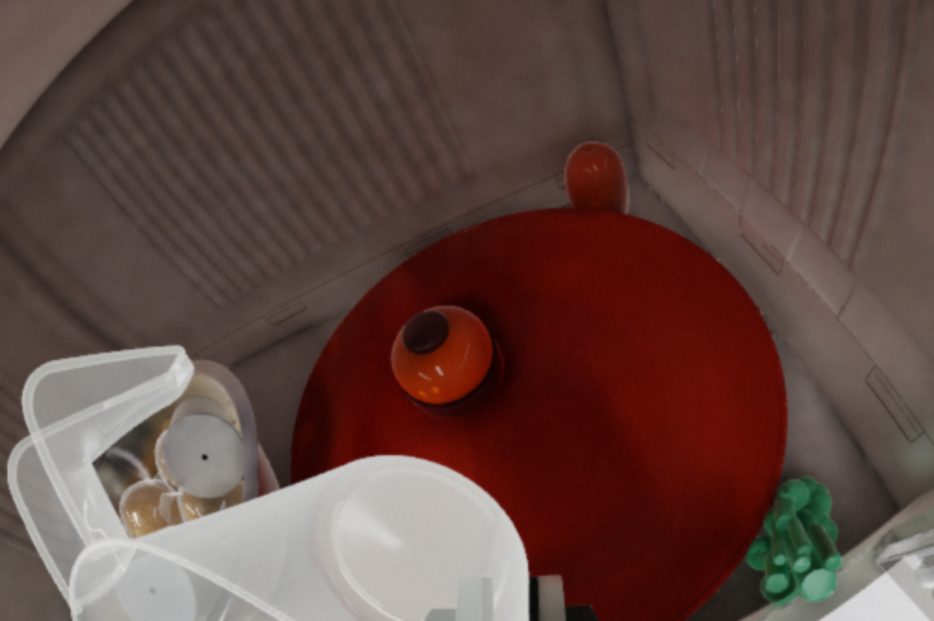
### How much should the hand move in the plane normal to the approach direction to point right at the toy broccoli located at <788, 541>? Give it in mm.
right by 86 mm and down by 23 mm

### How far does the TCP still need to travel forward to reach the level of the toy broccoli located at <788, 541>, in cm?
2.6 cm

